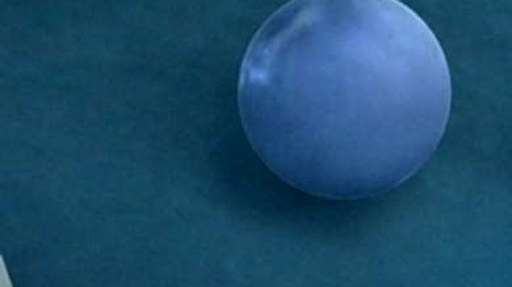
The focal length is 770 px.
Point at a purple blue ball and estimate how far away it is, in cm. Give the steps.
Position in the image: (328, 70)
Endpoints: (237, 93), (451, 93)
Size in the image = 451 - 237 = 214 px
Real size ≈ 5.9 cm
Depth = focal length × real size / size in the image = 770 × 5.9 / 214 = 21.2 cm
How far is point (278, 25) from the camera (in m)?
0.209
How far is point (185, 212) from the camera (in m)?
0.222
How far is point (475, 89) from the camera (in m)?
0.292
